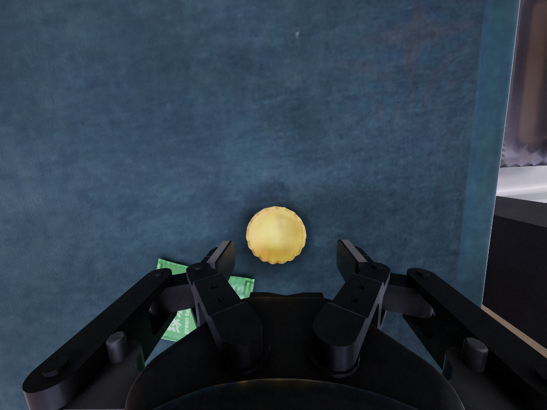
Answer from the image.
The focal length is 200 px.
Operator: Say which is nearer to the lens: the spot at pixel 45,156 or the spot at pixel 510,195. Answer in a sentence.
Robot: Between the spot at pixel 45,156 and the spot at pixel 510,195, the one closer to the camera is the spot at pixel 45,156.
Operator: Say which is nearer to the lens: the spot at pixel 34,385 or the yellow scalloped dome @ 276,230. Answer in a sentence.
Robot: Between the spot at pixel 34,385 and the yellow scalloped dome @ 276,230, the one closer to the camera is the spot at pixel 34,385.
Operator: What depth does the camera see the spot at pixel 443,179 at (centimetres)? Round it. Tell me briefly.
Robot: The camera depth at the spot at pixel 443,179 is 16cm.
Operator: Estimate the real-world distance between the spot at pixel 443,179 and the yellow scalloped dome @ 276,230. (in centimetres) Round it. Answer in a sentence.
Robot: The spot at pixel 443,179 and the yellow scalloped dome @ 276,230 sit about 14cm from each other.
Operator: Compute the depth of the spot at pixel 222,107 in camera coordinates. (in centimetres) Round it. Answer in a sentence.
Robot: The camera is separated from the spot at pixel 222,107 by 16cm.
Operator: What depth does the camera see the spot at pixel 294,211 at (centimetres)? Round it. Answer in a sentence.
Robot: The camera is separated from the spot at pixel 294,211 by 17cm.
